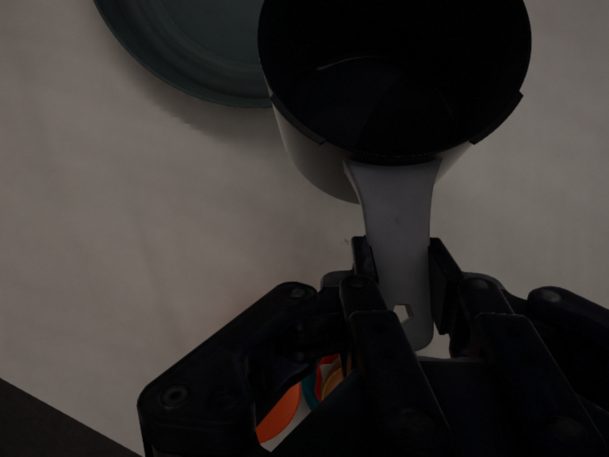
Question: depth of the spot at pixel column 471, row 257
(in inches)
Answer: 13.3in

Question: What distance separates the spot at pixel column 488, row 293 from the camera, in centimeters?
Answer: 11.8cm

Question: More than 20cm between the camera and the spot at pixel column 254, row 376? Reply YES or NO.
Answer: NO

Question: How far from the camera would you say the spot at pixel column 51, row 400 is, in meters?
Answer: 0.354m

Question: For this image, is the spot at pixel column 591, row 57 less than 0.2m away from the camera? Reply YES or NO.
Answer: NO

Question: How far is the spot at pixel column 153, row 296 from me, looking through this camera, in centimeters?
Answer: 34.4cm

